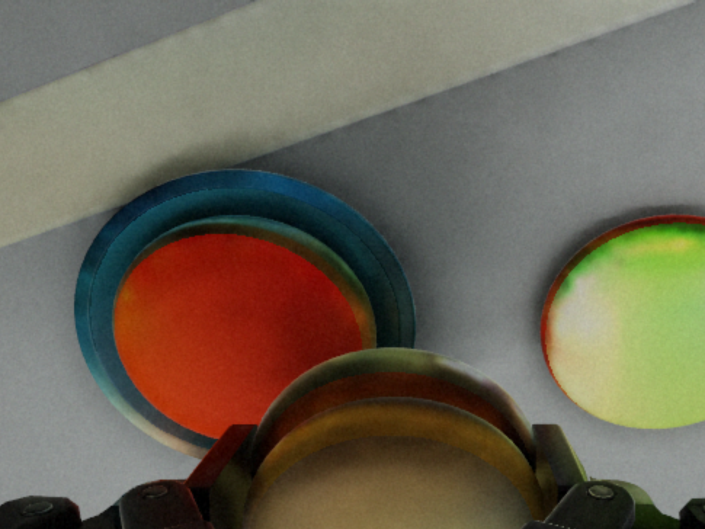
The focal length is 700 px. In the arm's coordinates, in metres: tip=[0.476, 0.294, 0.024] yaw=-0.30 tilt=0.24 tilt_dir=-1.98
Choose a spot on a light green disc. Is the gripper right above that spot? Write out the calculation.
Light green disc: at (691, 287)
Where the gripper would land: (411, 359)
Offset right in the image ≈ 0.082 m
Offset up in the image ≈ 0.030 m
Image right, in the arm's axes = (cos(yaw), sin(yaw)) = (cos(-0.30), sin(-0.30)) = (0.955, -0.296)
Image up, in the arm's axes = (-sin(yaw), cos(yaw)) = (0.296, 0.955)
Move = offset right × image right + offset up × image up = 0.082 × (0.955, -0.296) + 0.030 × (0.296, 0.955) = (0.087, 0.004) m
Goal = tip + move = (0.476, 0.294) + (0.087, 0.004) = (0.563, 0.298) m
Length of the move = √(0.087² + 0.004²) = 0.087 m
Lined up (within 0.02 m)? 0.087 ≥ 0.02, so no
